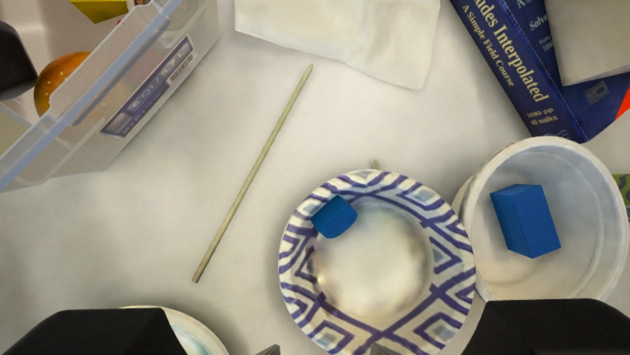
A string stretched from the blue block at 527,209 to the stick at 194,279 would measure 29.7 cm.
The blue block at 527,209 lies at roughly 24.4 cm from the camera.
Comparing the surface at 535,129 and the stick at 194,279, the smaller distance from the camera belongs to the stick at 194,279.
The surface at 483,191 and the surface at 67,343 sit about 30.9 cm from each other.
